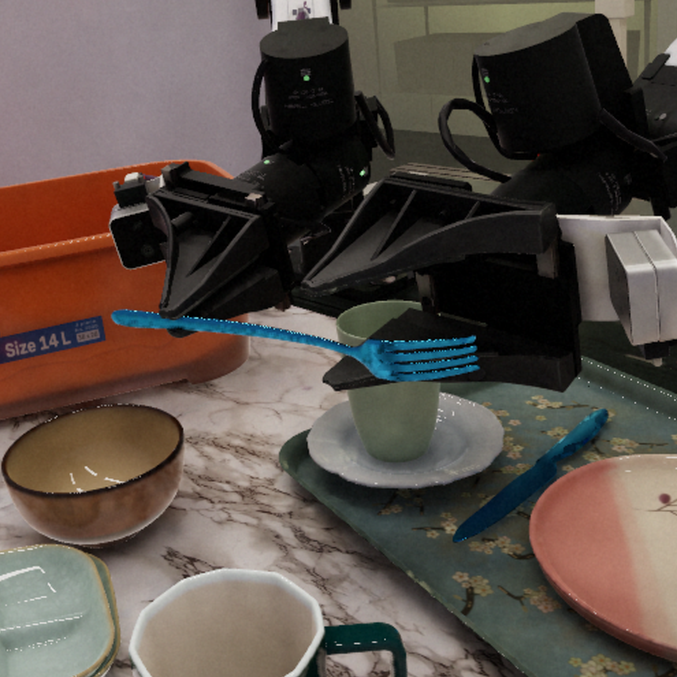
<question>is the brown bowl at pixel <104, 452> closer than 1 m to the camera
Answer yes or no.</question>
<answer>Yes</answer>
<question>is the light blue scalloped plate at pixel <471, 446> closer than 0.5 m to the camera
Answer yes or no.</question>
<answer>No</answer>
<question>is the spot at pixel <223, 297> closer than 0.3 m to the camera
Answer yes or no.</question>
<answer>No</answer>
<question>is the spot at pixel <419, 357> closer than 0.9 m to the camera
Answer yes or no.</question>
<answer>Yes</answer>
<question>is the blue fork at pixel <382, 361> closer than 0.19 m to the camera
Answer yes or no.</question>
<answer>No</answer>
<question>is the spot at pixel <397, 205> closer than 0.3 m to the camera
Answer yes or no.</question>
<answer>No</answer>
